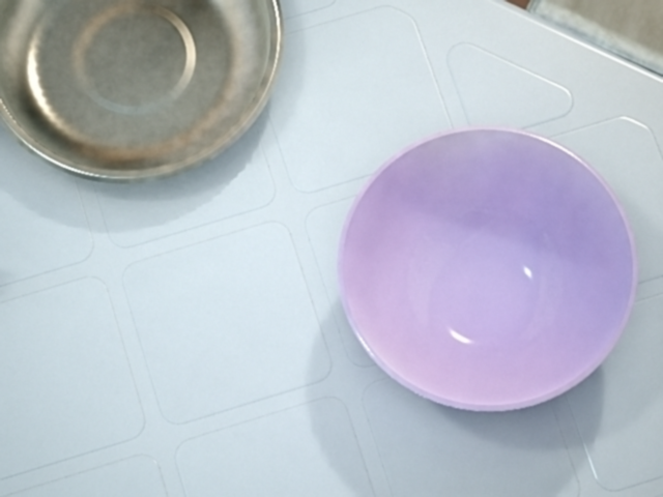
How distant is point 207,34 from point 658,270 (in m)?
0.282

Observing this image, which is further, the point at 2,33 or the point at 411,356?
the point at 2,33

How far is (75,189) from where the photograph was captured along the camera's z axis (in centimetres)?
122.5

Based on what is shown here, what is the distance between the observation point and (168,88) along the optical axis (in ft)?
4.070

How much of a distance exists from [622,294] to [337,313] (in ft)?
0.515

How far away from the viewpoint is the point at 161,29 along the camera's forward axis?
4.106 feet

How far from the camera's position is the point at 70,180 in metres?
1.227

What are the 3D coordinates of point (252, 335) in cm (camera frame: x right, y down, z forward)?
(-4.2, 4.7, 119.6)

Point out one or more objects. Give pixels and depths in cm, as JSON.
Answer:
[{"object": "purple bowl", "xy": [487, 268], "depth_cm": 119.7}]

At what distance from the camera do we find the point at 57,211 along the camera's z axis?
4.007ft

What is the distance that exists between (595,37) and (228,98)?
0.207 metres

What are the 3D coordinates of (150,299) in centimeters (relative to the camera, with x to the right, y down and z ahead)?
(-9.7, 2.8, 120.4)

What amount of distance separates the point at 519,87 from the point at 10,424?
333 mm

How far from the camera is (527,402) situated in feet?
3.638

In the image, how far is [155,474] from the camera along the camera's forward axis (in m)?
1.173

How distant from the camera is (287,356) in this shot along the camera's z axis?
1192 mm
